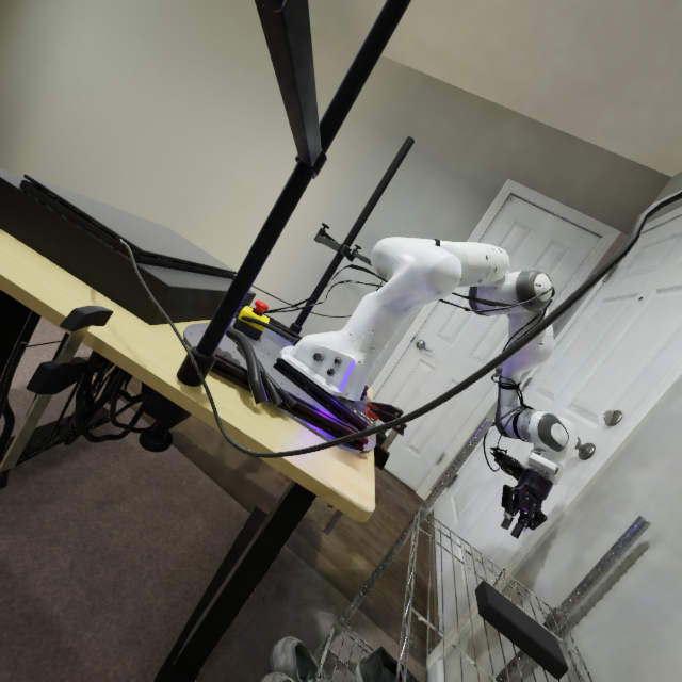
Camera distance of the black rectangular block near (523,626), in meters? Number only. 0.588
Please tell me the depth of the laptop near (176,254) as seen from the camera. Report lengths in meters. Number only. 0.679
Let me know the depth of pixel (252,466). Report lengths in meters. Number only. 1.530
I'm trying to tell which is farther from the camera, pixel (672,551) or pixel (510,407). pixel (510,407)
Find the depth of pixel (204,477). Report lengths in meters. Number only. 1.295
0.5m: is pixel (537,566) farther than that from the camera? Yes
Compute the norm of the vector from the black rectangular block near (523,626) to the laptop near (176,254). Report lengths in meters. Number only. 1.018
